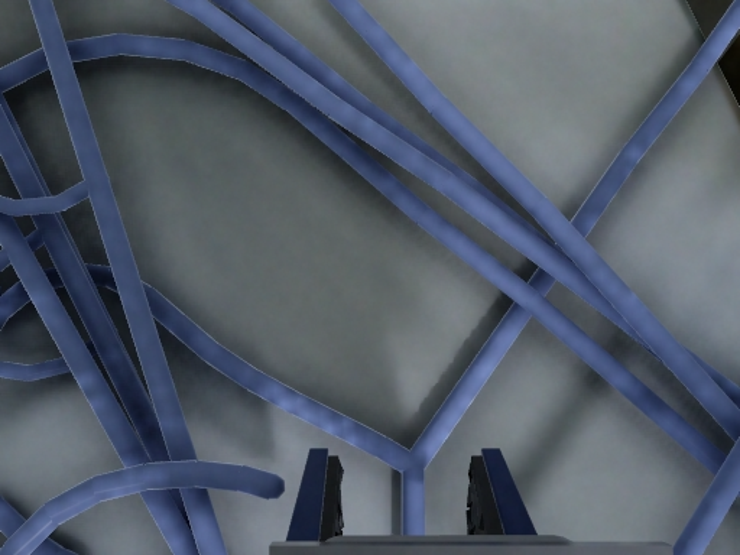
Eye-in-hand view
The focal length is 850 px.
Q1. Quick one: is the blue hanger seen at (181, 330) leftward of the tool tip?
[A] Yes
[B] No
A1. [A] Yes

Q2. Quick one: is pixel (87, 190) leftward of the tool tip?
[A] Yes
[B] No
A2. [A] Yes

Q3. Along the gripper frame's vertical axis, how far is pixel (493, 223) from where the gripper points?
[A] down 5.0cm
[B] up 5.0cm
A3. [B] up 5.0cm

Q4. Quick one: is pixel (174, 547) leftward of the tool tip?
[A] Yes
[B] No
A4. [A] Yes

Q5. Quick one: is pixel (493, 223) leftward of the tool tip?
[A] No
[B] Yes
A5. [A] No

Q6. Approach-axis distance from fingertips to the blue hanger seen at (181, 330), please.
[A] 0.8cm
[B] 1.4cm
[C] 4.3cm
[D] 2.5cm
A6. [C] 4.3cm

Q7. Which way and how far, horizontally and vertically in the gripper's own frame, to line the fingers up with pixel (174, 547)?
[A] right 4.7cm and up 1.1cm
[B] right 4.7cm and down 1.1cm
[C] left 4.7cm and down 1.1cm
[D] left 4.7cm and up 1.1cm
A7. [C] left 4.7cm and down 1.1cm

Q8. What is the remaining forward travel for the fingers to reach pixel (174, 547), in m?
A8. 0.005m

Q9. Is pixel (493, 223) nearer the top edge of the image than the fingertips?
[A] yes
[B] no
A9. [A] yes

